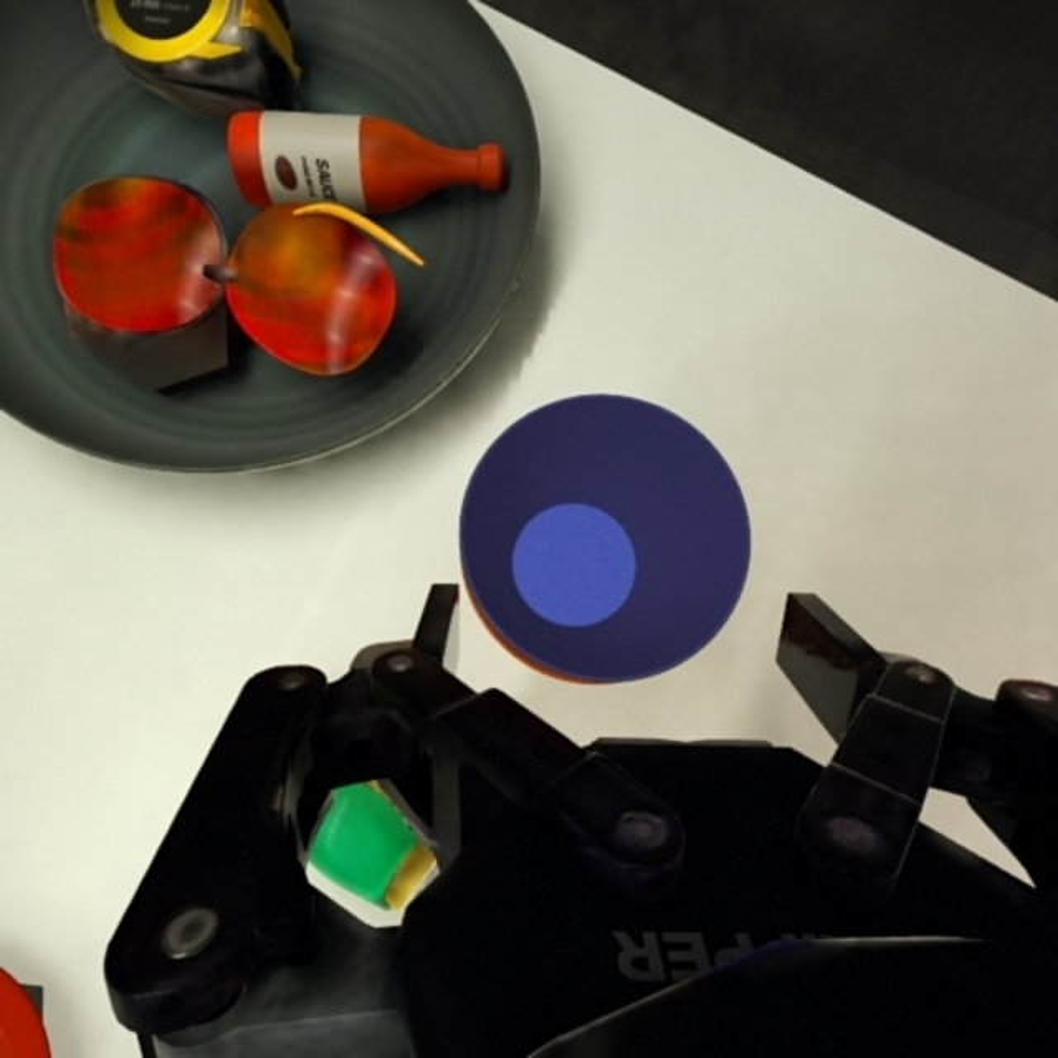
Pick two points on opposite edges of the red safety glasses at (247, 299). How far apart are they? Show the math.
True size ≈ 13.9 cm
Edges: (52, 268), (389, 323)
Size in the image = √((389 - 52)² + (323 - 268)²) = 341 px
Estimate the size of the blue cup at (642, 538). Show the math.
True size ≈ 7.9 cm
Edges: (459, 538), (750, 538)
Size in the image = 750 - 459 = 291 px
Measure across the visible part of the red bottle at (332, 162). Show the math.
True size ≈ 10.8 cm
Edges: (229, 157), (502, 171)
Size in the image = √((502 - 229)² + (171 - 157)²) = 273 px
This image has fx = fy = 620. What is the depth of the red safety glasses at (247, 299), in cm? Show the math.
Distance from the camera = focal length × true size / size in the image = 620 × 13.9 / 341 = 25.3 cm
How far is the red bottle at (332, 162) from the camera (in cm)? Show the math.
Distance from the camera = focal length × true size / size in the image = 620 × 10.8 / 273 = 24.5 cm
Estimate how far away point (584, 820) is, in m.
0.075
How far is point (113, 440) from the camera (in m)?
0.238
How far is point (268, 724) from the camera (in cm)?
9.7
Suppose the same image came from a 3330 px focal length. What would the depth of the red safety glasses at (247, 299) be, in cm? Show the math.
Distance from the camera = focal length × true size / size in the image = 3330 × 13.9 / 341 = 135.7 cm
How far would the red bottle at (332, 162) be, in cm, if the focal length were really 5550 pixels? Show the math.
Distance from the camera = focal length × true size / size in the image = 5550 × 10.8 / 273 = 219.6 cm
